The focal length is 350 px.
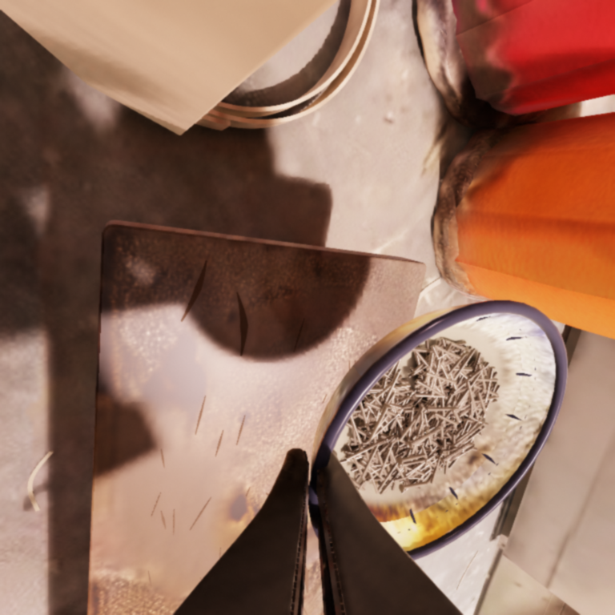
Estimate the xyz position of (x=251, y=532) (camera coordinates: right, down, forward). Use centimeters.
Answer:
(-1.0, 4.0, 6.2)

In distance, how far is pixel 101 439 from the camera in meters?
0.155

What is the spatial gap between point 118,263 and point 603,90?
0.324m

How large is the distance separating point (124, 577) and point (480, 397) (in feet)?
0.652

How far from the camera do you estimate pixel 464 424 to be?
0.429 feet

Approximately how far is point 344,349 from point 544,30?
232 millimetres

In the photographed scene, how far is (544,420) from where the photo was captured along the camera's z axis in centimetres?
12.9

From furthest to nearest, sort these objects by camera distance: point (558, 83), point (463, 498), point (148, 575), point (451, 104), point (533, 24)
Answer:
point (451, 104) → point (558, 83) → point (533, 24) → point (148, 575) → point (463, 498)

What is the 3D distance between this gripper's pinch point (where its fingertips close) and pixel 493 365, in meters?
0.076

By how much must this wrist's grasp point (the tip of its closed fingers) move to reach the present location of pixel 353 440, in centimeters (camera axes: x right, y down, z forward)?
(1.4, -0.4, 0.9)

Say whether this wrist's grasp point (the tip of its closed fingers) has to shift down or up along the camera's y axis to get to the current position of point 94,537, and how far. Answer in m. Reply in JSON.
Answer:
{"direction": "down", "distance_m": 0.063}

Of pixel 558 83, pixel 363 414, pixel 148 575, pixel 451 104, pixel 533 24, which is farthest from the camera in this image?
pixel 451 104

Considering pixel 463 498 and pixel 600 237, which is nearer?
pixel 463 498

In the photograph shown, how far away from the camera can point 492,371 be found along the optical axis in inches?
4.95

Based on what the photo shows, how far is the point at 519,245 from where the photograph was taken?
0.268 meters

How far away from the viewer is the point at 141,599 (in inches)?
7.50

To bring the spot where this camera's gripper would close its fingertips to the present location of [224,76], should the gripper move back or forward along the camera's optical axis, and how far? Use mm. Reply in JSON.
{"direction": "back", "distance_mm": 58}

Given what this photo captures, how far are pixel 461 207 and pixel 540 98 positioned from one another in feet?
0.304

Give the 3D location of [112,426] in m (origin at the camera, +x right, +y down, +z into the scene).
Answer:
(-0.087, 0.053, 0.155)

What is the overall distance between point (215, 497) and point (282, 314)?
0.109 metres

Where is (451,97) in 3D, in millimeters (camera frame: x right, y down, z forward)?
(117, -172, 285)

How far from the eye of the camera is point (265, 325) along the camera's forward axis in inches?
6.86

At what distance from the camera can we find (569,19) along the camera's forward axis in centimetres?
20.3

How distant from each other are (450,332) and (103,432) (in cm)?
15.0

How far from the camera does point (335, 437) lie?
86 millimetres

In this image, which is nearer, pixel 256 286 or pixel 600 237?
pixel 256 286

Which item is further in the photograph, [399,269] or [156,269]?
[399,269]
